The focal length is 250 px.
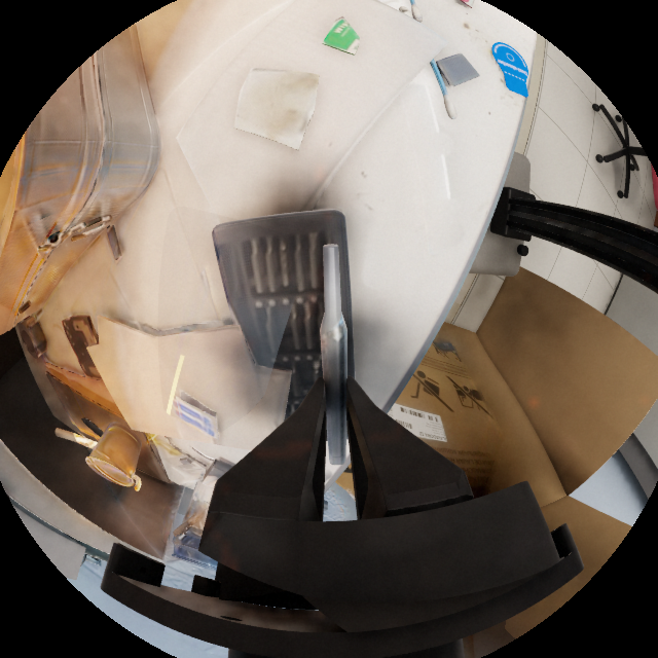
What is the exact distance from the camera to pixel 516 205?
509 millimetres

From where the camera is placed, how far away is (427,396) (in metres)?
0.594

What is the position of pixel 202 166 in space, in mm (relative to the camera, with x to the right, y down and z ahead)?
(-65, -84, 98)

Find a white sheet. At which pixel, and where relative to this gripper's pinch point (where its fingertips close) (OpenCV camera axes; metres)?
(250,185), offset (-0.042, -0.099, -0.011)

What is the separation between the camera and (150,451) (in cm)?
22.4

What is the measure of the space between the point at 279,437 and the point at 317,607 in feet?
0.145

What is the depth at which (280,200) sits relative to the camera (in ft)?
0.365

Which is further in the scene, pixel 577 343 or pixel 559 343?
pixel 559 343

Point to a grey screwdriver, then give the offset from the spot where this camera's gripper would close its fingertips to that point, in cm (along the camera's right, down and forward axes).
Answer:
(334, 327), offset (-0.1, -2.8, -2.3)

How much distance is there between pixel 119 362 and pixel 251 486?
0.180 metres

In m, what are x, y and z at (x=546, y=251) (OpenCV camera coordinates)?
(1.071, -0.382, 0.858)

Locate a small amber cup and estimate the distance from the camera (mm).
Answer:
(110, 452), 160 mm

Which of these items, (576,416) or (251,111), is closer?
(251,111)

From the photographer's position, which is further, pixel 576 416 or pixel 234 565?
pixel 576 416

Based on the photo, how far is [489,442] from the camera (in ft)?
1.667

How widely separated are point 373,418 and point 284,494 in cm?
3.8

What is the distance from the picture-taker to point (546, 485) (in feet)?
1.313

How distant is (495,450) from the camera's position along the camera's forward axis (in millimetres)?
486

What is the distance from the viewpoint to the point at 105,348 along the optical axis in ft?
0.458

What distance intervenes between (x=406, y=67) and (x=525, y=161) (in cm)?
89.2
